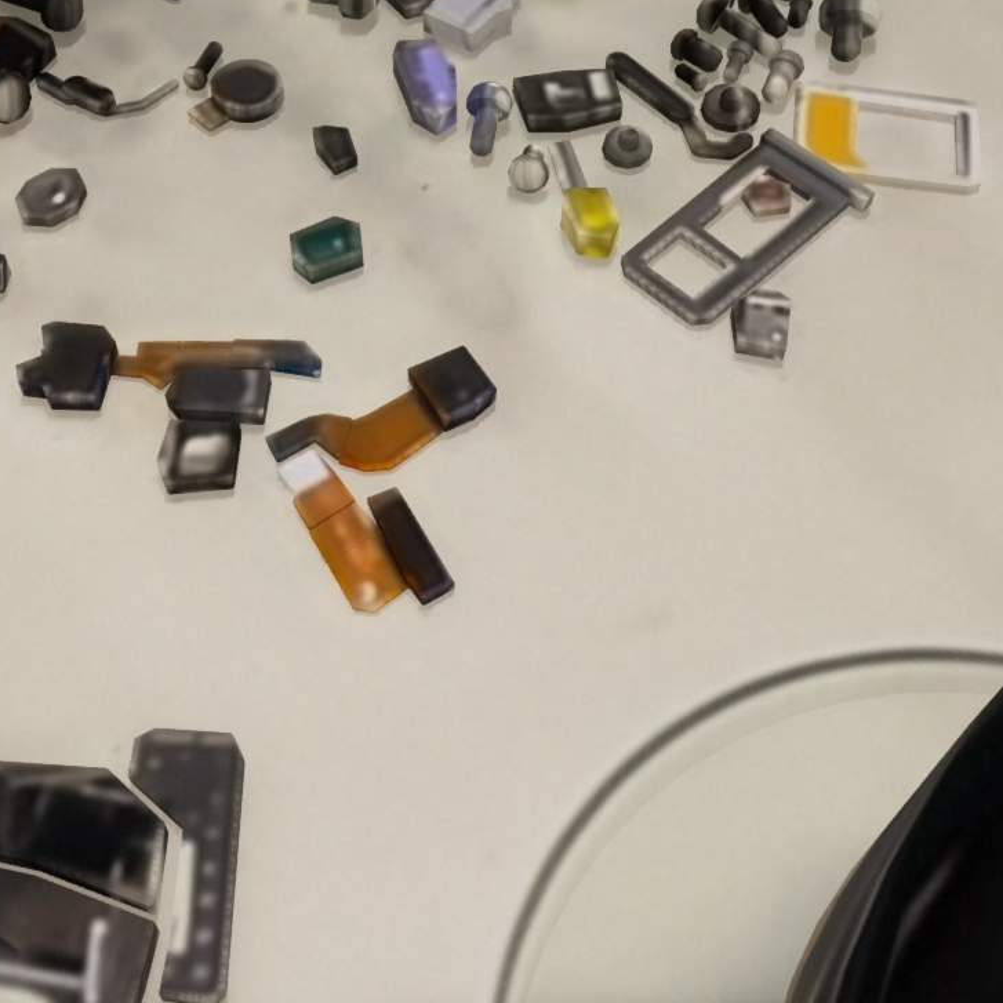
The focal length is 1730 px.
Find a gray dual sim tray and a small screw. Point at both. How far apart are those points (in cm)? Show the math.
Gray dual sim tray: pixel (843, 193), depth ≈ 24.2 cm
Small screw: pixel (484, 105), depth ≈ 25.1 cm
Gap across the image ≈ 5.2 cm
Depth gap = 25.1 - 24.2 = 0.9 cm
Distance = sqrt(gap across the image^2 + depth gap^2) = sqrt(5.2^2 + 0.9^2) = 5.3 cm
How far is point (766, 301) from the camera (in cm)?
23.2
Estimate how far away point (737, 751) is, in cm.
20.1
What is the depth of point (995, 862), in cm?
6.3
